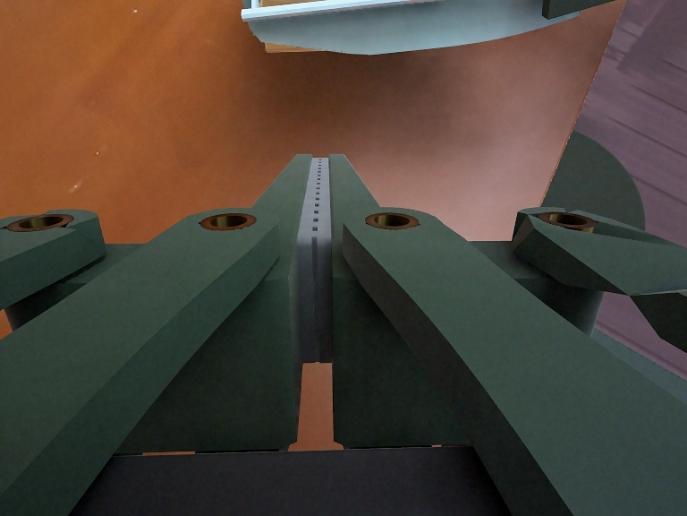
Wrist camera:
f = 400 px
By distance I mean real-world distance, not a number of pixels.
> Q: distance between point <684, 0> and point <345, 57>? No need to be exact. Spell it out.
One hundred sixty-three centimetres
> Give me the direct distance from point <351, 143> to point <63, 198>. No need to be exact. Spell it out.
Fifteen centimetres
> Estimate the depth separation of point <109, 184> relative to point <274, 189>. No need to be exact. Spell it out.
Thirteen centimetres
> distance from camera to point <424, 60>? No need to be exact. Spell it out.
Twenty-four centimetres
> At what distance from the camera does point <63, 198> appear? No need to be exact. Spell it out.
Twenty-one centimetres
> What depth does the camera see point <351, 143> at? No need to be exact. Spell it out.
Twenty-two centimetres
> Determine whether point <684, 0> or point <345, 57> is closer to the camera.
Point <345, 57>
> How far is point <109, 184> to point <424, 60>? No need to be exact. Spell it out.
Nineteen centimetres
